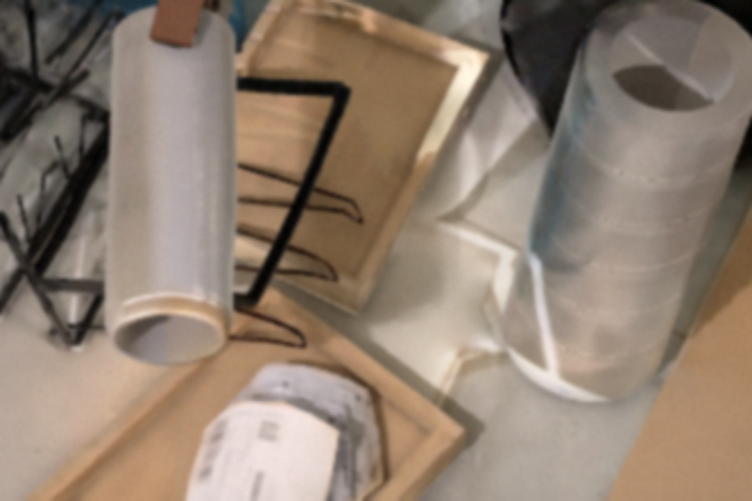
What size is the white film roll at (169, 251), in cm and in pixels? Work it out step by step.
Physical size ≈ 19.4 cm
Endpoints: (166, 364), (177, 47)
Apparent size = √((177 - 166)² + (364 - 47)²) = 317 px
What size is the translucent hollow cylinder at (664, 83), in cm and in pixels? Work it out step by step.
Physical size ≈ 12.3 cm
Endpoints: (634, 176), (693, 0)
Apparent size = √((693 - 634)² + (176 - 0)²) = 186 px
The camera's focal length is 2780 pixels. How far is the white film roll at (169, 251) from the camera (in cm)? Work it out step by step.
Distance = focal length · physical size / apparent size = 2780 · 19.4 / 317 = 170.1 cm
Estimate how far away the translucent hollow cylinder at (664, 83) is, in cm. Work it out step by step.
Distance = focal length · physical size / apparent size = 2780 · 12.3 / 186 = 183.8 cm
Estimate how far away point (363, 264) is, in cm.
196.4
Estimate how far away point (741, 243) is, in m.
2.02
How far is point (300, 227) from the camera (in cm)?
197.9
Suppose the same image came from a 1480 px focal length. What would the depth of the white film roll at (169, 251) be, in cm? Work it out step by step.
Distance = focal length · physical size / apparent size = 1480 · 19.4 / 317 = 90.6 cm
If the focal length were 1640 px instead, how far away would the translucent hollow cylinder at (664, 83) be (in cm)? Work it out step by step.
Distance = focal length · physical size / apparent size = 1640 · 12.3 / 186 = 108.5 cm
